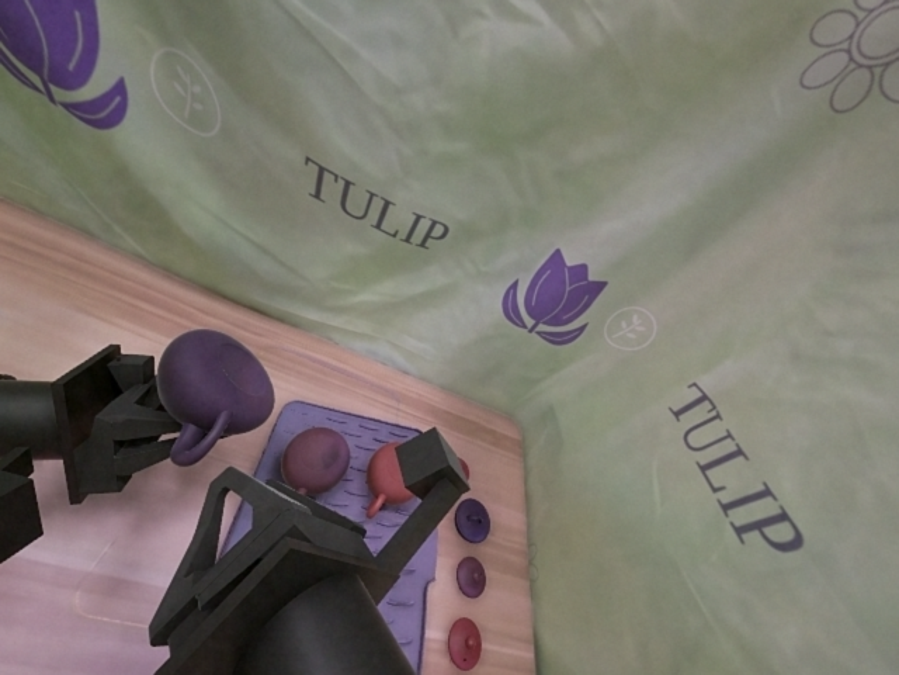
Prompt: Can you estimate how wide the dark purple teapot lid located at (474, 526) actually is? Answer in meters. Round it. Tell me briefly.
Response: Roughly 0.06 meters.

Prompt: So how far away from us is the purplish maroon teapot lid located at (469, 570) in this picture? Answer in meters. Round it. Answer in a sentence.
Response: The camera is 0.43 meters from the purplish maroon teapot lid located at (469, 570).

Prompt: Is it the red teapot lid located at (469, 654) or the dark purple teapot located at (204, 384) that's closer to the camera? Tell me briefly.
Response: The dark purple teapot, I think.

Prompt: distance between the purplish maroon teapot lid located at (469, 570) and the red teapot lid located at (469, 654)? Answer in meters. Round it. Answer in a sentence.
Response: It comes to 0.08 meters.

